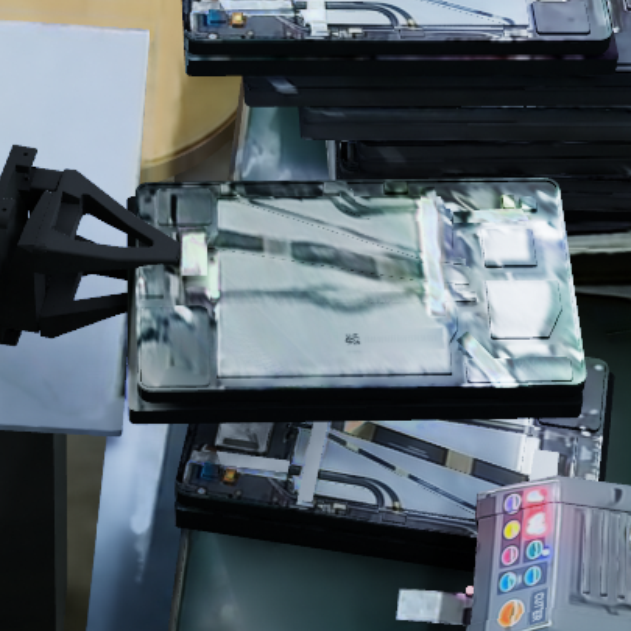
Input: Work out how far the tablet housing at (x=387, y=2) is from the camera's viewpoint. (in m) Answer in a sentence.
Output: The camera sees the tablet housing at (x=387, y=2) at a depth of 1.60 meters.
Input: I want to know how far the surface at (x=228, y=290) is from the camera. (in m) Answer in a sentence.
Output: The camera is separated from the surface at (x=228, y=290) by 1.55 meters.
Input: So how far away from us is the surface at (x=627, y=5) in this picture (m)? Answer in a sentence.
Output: The distance between the lens and the surface at (x=627, y=5) is 1.65 meters.
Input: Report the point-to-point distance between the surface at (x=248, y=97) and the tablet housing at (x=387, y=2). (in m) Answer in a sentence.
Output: The surface at (x=248, y=97) and the tablet housing at (x=387, y=2) are 0.10 meters apart.
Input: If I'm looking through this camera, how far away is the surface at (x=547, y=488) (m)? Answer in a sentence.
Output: The distance between the lens and the surface at (x=547, y=488) is 1.50 meters.
